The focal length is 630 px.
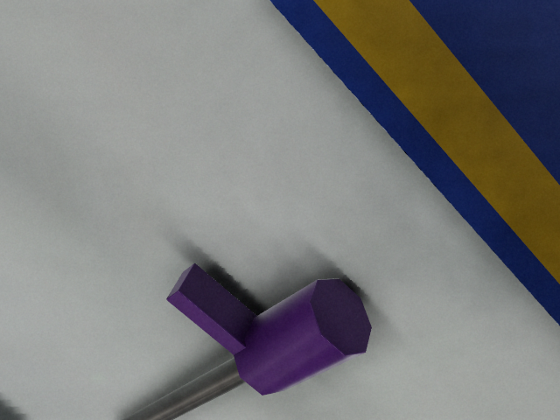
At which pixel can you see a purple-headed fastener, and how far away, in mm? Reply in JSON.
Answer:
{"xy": [295, 357], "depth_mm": 125}

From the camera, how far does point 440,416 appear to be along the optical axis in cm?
15.0

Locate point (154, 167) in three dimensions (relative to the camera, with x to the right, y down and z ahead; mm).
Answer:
(-26, -9, 129)

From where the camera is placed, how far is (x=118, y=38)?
11.5 cm

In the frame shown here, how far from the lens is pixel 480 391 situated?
0.14 m

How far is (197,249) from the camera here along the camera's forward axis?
139mm

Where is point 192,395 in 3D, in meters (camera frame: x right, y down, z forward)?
(-0.021, 0.045, 0.153)

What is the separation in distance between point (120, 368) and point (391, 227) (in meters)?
0.09

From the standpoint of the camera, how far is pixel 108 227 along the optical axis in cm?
14.2

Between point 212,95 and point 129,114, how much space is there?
0.02 meters

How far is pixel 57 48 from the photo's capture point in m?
0.12

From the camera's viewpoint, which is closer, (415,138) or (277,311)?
(415,138)

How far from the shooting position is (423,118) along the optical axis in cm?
9.4

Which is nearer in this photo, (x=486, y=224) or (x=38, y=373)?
(x=486, y=224)

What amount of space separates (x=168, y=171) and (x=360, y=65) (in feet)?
0.17

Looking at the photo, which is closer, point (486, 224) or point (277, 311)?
point (486, 224)

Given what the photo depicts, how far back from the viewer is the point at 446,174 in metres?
0.10
